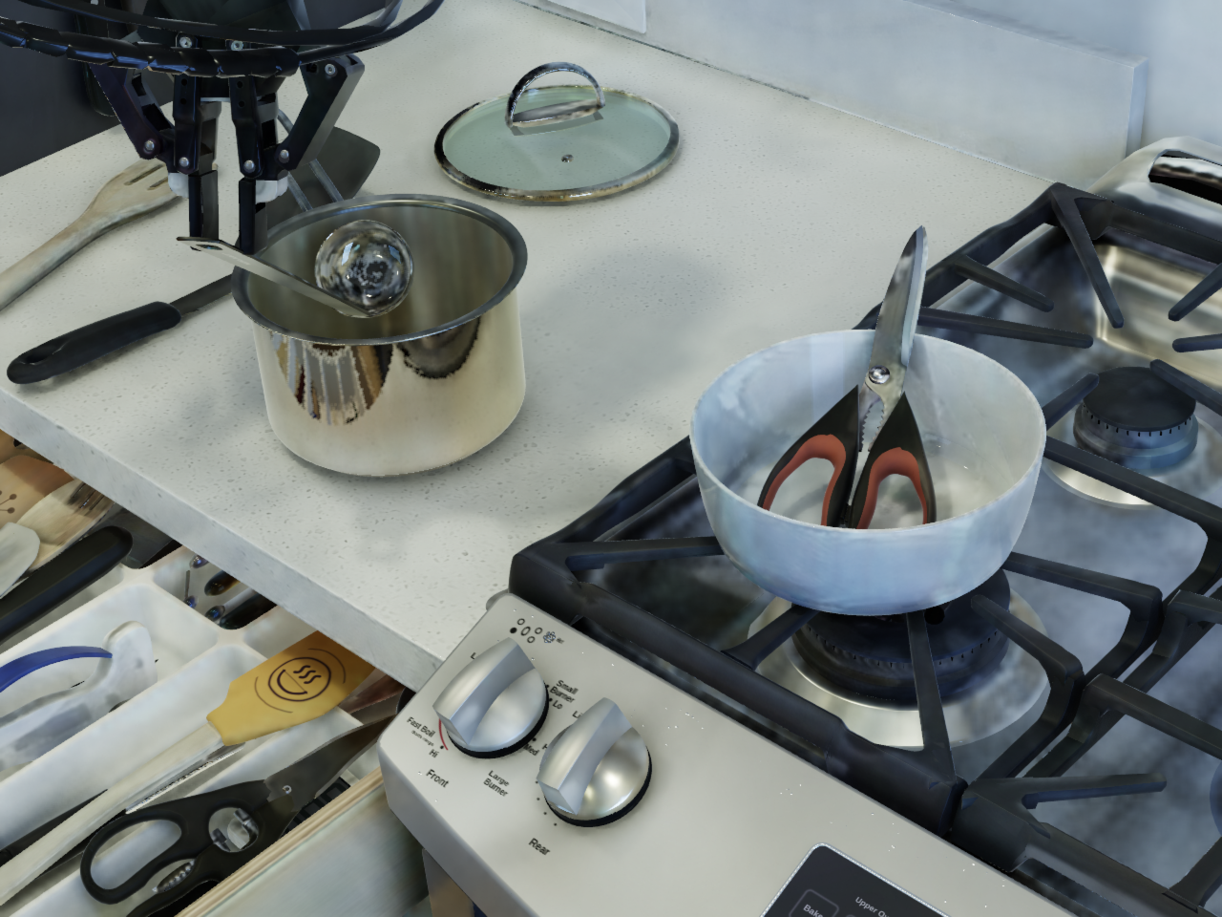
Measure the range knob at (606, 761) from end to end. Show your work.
Physical size ~ 5.4 cm
Edge pixels: (549, 808), (640, 735)
Size in the image = sqrt((640 - 549)**2 + (808 - 735)**2) = 117 px
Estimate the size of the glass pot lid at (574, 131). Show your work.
Physical size ~ 18.0 cm
Edge pixels: (439, 131), (679, 131)
Size in the image = 679 - 439 = 240 px
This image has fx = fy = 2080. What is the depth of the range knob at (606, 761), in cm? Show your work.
Depth = focal length * physical size / size in the image = 2080 * 5.4 / 117 = 96.0 cm
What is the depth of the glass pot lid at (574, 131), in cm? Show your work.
Depth = focal length * physical size / size in the image = 2080 * 18.0 / 240 = 156.0 cm
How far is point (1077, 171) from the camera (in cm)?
144.3
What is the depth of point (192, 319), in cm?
137.2
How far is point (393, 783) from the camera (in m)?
1.031
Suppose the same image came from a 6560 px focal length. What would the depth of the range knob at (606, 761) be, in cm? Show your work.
Depth = focal length * physical size / size in the image = 6560 * 5.4 / 117 = 302.8 cm
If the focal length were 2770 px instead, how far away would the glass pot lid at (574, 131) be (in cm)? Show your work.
Depth = focal length * physical size / size in the image = 2770 * 18.0 / 240 = 207.8 cm
